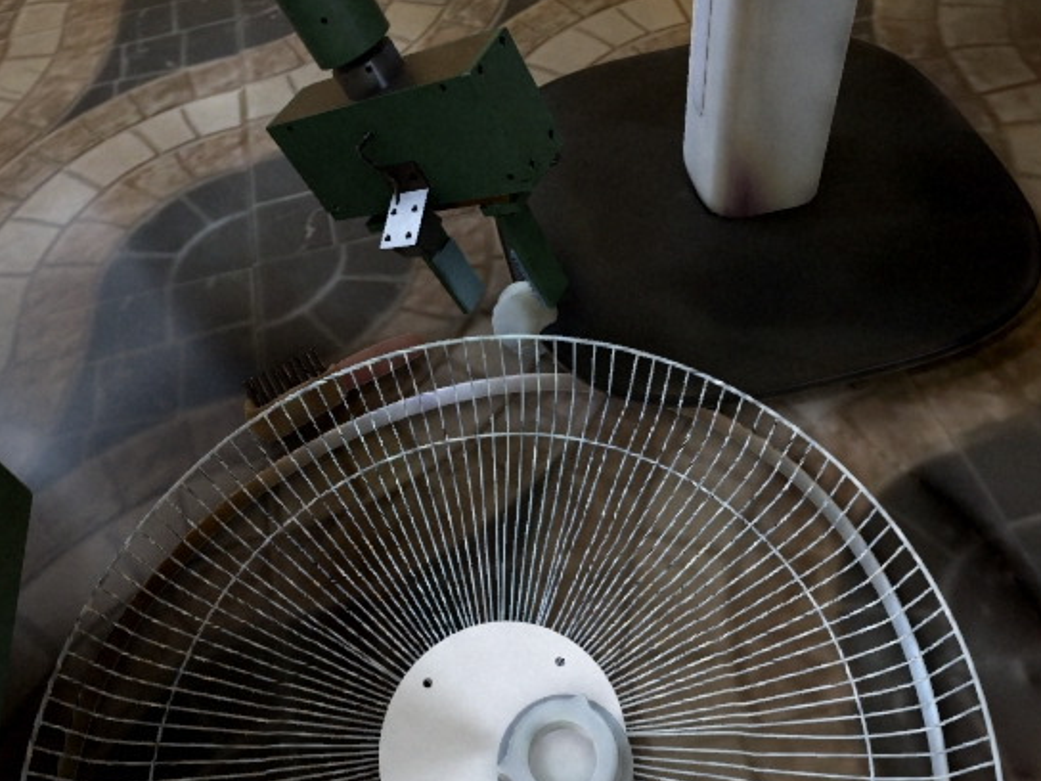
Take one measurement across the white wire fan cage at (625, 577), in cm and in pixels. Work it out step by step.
Actual size ≈ 42.6 cm
Opposite edges: (101, 577), (931, 577)
Size in pixels = 931 − 101 = 830 px
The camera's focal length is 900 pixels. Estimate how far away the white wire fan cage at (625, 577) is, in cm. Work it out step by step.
Distance from the camera = focal length × actual size / size in pixels = 900 × 42.6 / 830 = 46.2 cm
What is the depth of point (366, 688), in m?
0.478
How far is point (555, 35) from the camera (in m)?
0.814
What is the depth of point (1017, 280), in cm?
55.8
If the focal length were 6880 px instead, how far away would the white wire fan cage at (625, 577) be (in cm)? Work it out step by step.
Distance from the camera = focal length × actual size / size in pixels = 6880 × 42.6 / 830 = 353.1 cm
